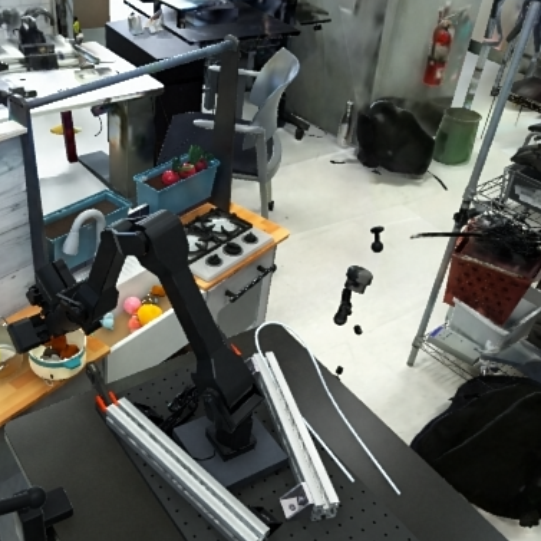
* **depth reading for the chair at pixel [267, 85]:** 2.8 metres
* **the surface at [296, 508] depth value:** 1.1 metres
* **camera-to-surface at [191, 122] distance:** 2.8 metres
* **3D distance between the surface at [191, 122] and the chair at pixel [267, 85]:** 0.4 metres
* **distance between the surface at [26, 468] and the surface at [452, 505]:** 0.7 metres
